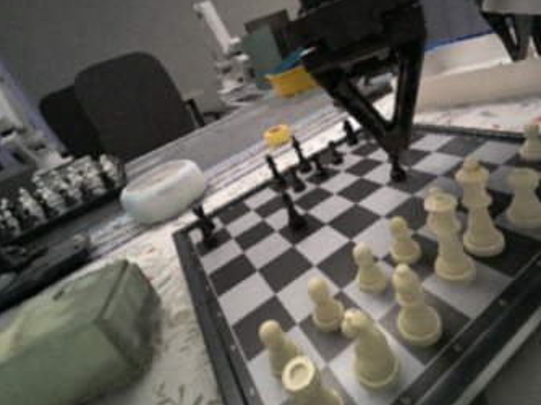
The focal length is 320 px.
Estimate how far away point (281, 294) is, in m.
0.179
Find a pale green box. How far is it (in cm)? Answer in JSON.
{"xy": [88, 315], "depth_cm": 17.8}
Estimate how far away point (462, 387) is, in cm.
10.7
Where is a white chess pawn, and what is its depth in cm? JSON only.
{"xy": [276, 352], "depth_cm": 13.3}
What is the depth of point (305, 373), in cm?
10.6
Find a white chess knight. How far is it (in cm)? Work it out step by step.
Location: (376, 366)
Edge pixels: (360, 311), (384, 392)
Span in the image = √((384 - 360)² + (392 - 311)²) = 84 px
Physical span ≈ 3.1 cm
Depth = focal length × physical span / span in the image = 320 × 3.1 / 84 = 11.8 cm
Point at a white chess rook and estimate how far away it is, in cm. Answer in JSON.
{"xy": [295, 383], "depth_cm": 10.3}
